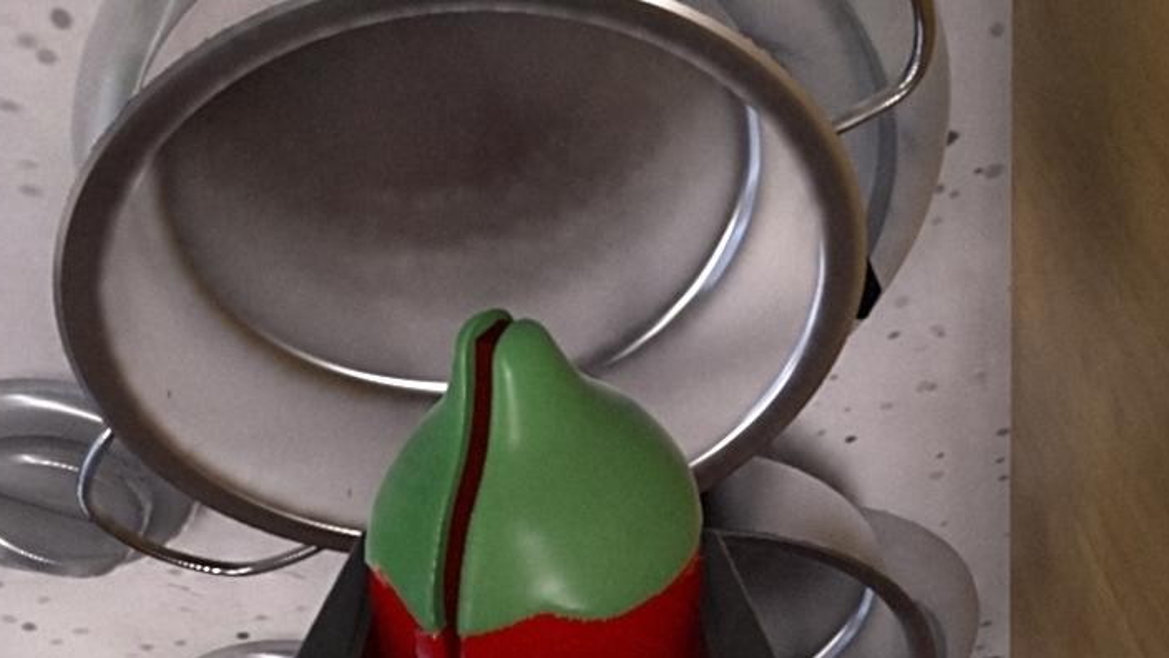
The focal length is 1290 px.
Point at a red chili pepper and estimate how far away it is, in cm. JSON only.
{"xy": [503, 585], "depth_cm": 10.7}
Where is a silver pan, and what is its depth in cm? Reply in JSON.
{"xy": [289, 329], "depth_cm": 19.0}
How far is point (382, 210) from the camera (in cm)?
17.5
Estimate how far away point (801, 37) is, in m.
0.18
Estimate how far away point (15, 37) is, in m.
0.17
